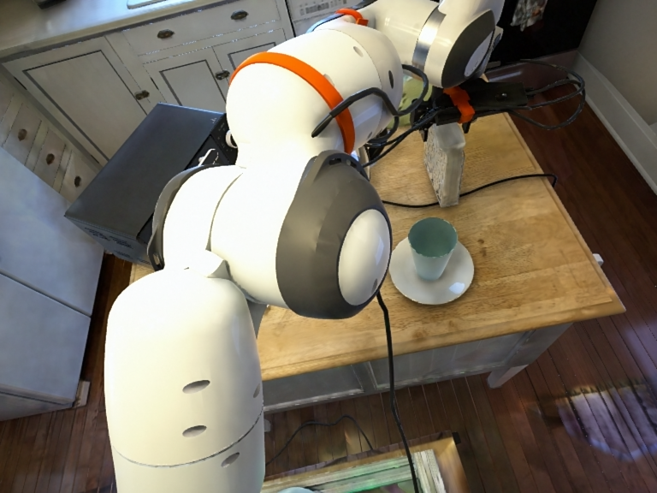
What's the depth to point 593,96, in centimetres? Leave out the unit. 211.3
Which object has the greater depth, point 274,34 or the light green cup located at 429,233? point 274,34
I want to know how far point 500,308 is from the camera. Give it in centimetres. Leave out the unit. 75.2
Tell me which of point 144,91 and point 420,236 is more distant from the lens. point 144,91
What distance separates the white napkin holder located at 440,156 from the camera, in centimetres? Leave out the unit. 79.8
